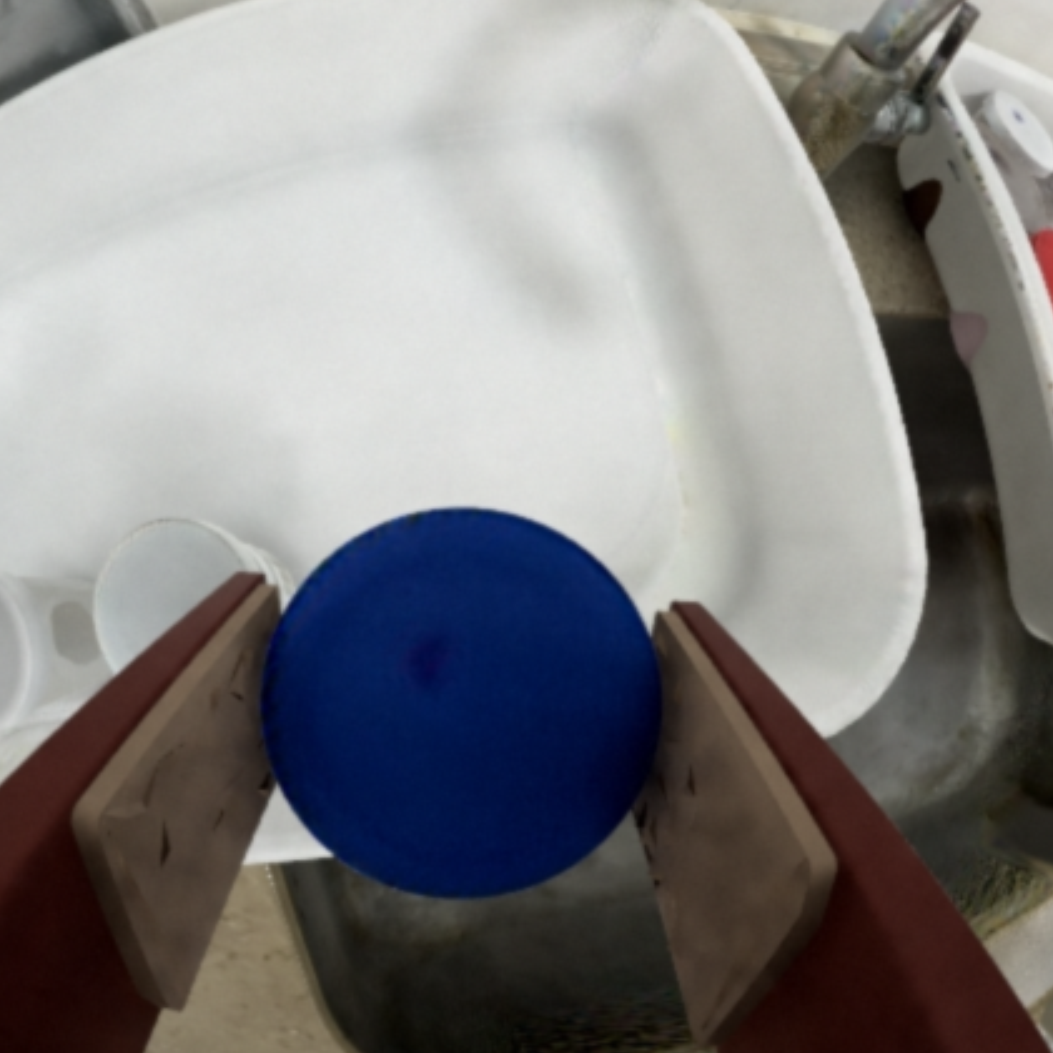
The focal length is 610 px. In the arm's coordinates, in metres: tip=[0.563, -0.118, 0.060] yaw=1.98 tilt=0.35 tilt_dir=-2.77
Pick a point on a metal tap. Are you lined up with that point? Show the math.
Metal tap: pixel (856, 89)
Where the gripper would land: (459, 645)
Error right in the image ≈ 0.108 m
Error up in the image ≈ 0.166 m
Image right, in the arm's axes = (cos(yaw), sin(yaw)) = (cos(1.98), sin(1.98)) = (-0.398, 0.917)
Image up, in the arm's axes = (-sin(yaw), cos(yaw)) = (-0.917, -0.398)
Move = error right × image right + error up × image up = 0.108 × (-0.398, 0.917) + 0.166 × (-0.917, -0.398) = (-0.195, 0.033) m
Target = tip + move = (0.563, -0.118) + (-0.195, 0.033) = (0.368, -0.085) m
Distance to move = √((-0.195)² + 0.033²) = 0.198 m
Lined up (within 0.02 m)? 0.198 ≥ 0.02, so no
